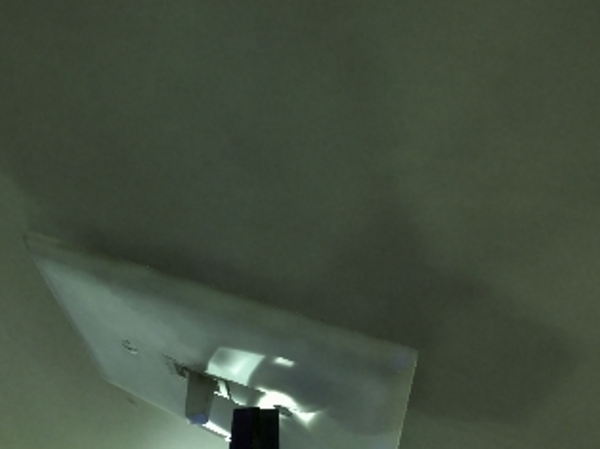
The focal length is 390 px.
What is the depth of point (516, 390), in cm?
7.5
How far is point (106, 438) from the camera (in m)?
0.258
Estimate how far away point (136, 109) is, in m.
0.077
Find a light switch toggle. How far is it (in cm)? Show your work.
Position in the image: (193, 404)
Edges: (199, 372), (203, 423)
Size in pixels = √((203 − 199)² + (423 − 372)²) = 51 px
True size ≈ 1.5 cm
Depth = focal length × true size / size in pixels = 390 × 1.5 / 51 = 11.5 cm
